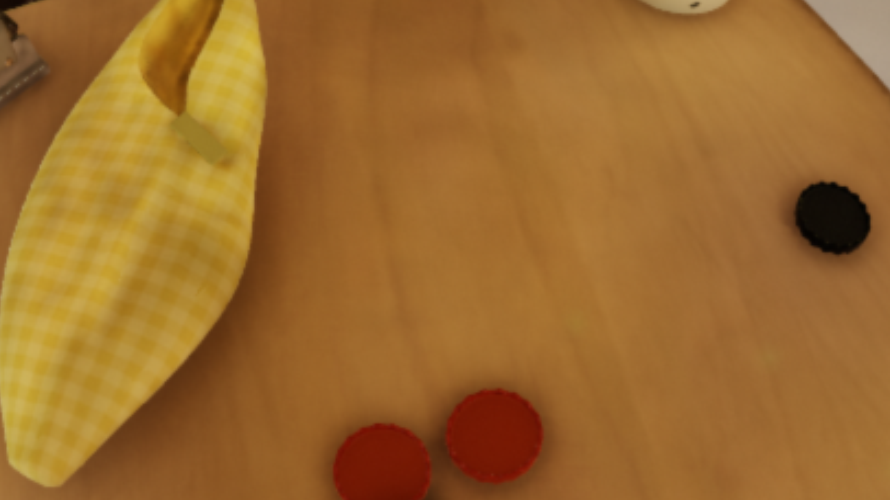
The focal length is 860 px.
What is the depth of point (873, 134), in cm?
32.5
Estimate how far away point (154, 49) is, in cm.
32.7
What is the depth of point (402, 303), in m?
0.308
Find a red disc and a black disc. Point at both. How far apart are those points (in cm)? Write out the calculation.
Red disc: pixel (507, 424), depth ≈ 27.5 cm
Black disc: pixel (814, 213), depth ≈ 30.2 cm
Offset across the image ≈ 14.6 cm
Depth offset = 30.2 - 27.5 = 2.7 cm
Distance = √(offset across the image² + depth offset²) = √(14.6² + 2.7²) = 14.8 cm
